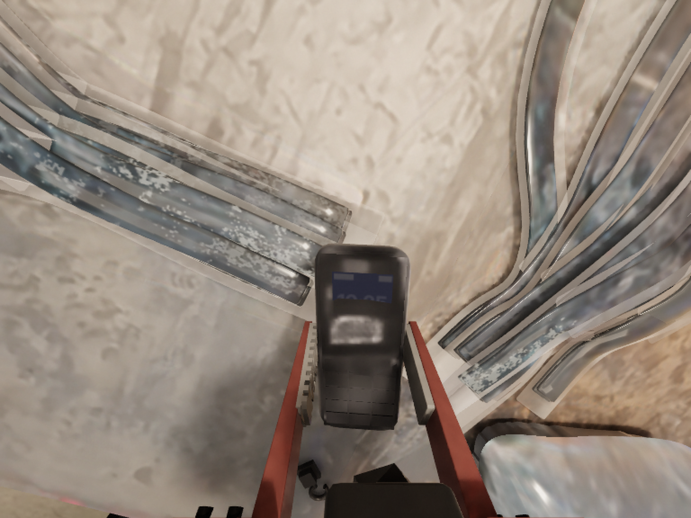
- Estimate the true distance between the point at (380, 188) and the small black mobile phone at (373, 304). Use meters. No need to be exact. Reply in plain English.
- Close to 0.10 m.
- quick q: the small black mobile phone at (373, 304) under 0.2 m from the cam?
- Yes
- Say the depth of the speckled blue-grey strips at (113, 153). Use meters. No need to be exact. Reply in plain English.
- Looks like 0.14 m.
- Find the distance between the point at (641, 218) and the camera. Use meters. No need to be exact. Reply in plain English.
- That's 0.18 m.
- Identify the one closer to the camera: the point at (291, 421) or the point at (85, 380). Reply in plain English.
- The point at (291, 421) is closer.
